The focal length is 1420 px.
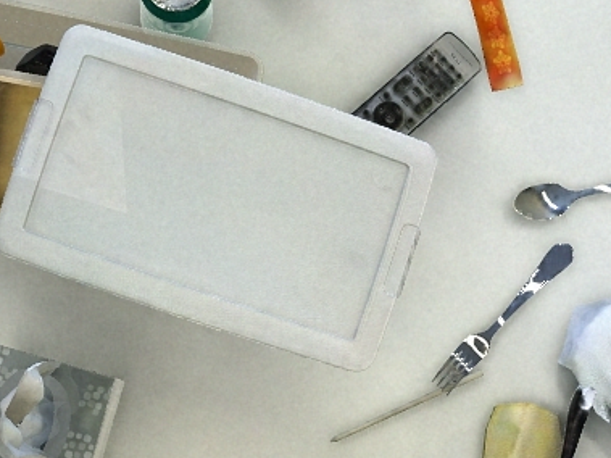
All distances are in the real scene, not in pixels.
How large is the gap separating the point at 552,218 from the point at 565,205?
18mm

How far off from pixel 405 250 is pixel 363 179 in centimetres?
6.9

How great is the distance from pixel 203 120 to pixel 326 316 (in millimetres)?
192

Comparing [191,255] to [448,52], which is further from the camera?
[448,52]

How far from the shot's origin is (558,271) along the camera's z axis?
130.9cm

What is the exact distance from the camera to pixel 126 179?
3.843 feet

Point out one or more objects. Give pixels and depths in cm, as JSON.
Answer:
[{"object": "white bin lid", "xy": [137, 154], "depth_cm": 117.4}]

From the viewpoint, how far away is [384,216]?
1.19 metres

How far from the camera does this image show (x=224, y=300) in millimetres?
1171

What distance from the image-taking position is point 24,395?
105.8 cm

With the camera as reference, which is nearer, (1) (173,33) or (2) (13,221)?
(2) (13,221)

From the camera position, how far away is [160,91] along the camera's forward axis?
3.868 ft

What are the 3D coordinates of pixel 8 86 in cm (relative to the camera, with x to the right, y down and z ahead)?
(-26.3, -12.6, 125.1)

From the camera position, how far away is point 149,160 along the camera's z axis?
117.4 centimetres

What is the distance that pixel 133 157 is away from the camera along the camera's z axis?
1173 mm

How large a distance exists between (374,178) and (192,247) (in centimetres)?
16.3

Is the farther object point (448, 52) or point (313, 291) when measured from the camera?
point (448, 52)

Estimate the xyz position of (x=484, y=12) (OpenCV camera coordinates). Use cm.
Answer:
(16.8, -20.3, 133.5)
